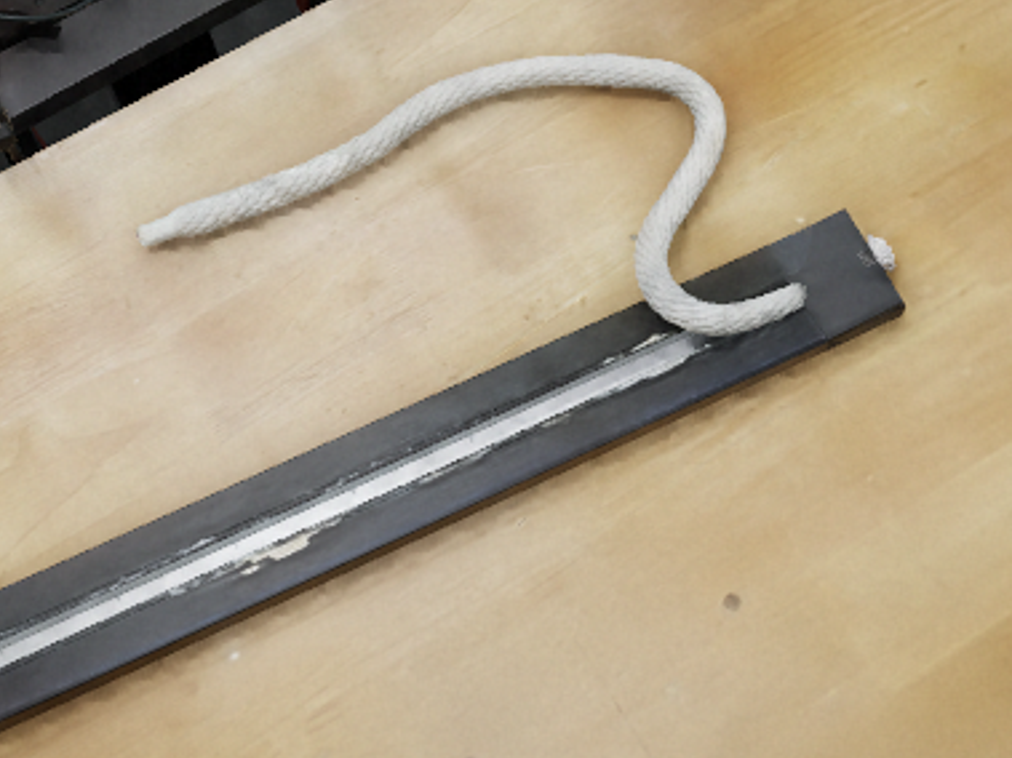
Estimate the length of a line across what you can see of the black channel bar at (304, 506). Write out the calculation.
Actual span ≈ 6.9 cm
Edges: (284, 462), (336, 576)
Span in the image = √((336 − 284)² + (576 − 462)²) = 125 px
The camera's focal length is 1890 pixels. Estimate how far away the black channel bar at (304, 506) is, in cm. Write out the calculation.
Depth = focal length × actual span ÷ span in the image = 1890 × 6.9 ÷ 125 = 104.3 cm
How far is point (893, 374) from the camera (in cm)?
104.7
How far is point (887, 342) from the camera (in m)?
1.055
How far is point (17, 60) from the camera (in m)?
1.135
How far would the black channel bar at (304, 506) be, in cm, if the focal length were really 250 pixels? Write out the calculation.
Depth = focal length × actual span ÷ span in the image = 250 × 6.9 ÷ 125 = 13.8 cm
